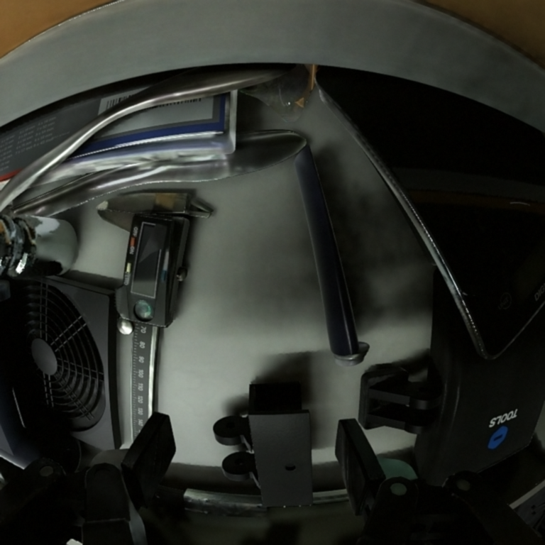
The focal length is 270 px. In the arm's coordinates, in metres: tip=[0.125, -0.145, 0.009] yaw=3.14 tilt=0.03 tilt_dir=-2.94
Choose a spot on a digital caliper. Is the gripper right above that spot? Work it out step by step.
Digital caliper: at (164, 237)
Spot straight below the gripper: (257, 377)
Gap right in the picture: about -0.049 m
Gap up in the picture: about 0.084 m
Picture right, in the arm's axes = (cos(yaw), sin(yaw)) = (cos(3.14), sin(3.14)) = (-1.000, 0.002)
Picture up, in the arm's axes = (-sin(yaw), cos(yaw)) = (-0.002, -1.000)
Move = gap right * picture right + gap up * picture up = -0.049 * (-1.000, 0.002) + 0.084 * (-0.002, -1.000) = (0.049, -0.084) m
Goal = tip + move = (0.125, -0.145) + (0.049, -0.084) = (0.174, -0.229) m
Distance to move = sqrt(0.049^2 + (-0.084)^2) = 0.097 m
Lined up (within 0.02 m)? 0.097 >= 0.02, so no
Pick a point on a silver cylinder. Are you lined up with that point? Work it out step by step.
Silver cylinder: at (45, 255)
Spot straight below the gripper: (257, 377)
Gap right in the picture: about -0.122 m
Gap up in the picture: about 0.077 m
Picture right, in the arm's axes = (cos(yaw), sin(yaw)) = (cos(3.14), sin(3.14)) = (-1.000, 0.002)
Picture up, in the arm's axes = (-sin(yaw), cos(yaw)) = (-0.002, -1.000)
Move = gap right * picture right + gap up * picture up = -0.122 * (-1.000, 0.002) + 0.077 * (-0.002, -1.000) = (0.122, -0.077) m
Goal = tip + move = (0.125, -0.145) + (0.122, -0.077) = (0.247, -0.222) m
Distance to move = sqrt(0.122^2 + (-0.077)^2) = 0.144 m
Lined up (within 0.02 m)? 0.144 >= 0.02, so no
